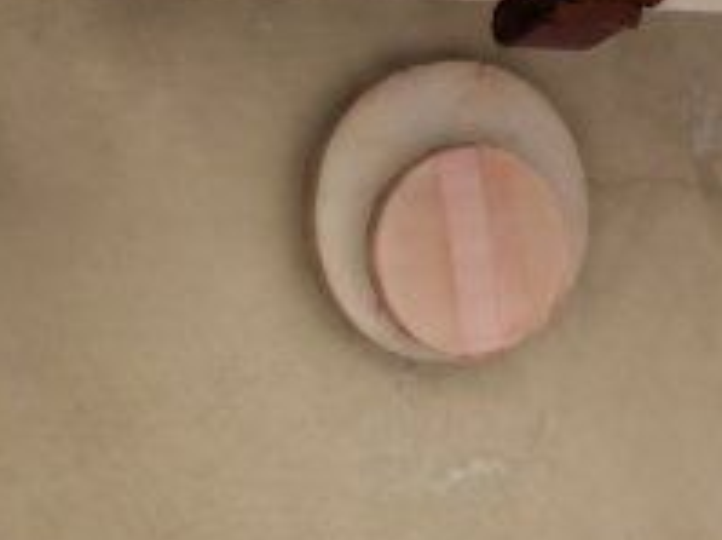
is the spot at 38,85 behind the spot at 694,396 depth-wise

No.

Depth to the small pink powder puff near 506,259, please.

~378 mm.

Compute the depth of the round cream disc near 477,99 in camera coordinates.

~380 mm.

